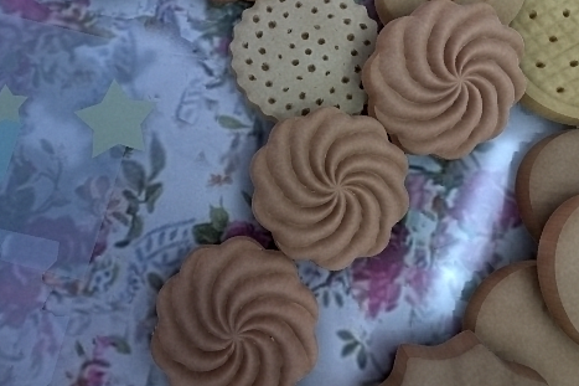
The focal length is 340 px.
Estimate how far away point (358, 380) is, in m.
0.09
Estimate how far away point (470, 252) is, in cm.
9.7
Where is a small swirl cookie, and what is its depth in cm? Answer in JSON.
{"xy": [217, 307], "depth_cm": 8.2}
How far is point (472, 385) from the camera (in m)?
0.08
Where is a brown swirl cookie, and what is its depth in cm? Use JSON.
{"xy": [448, 56], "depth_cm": 8.7}
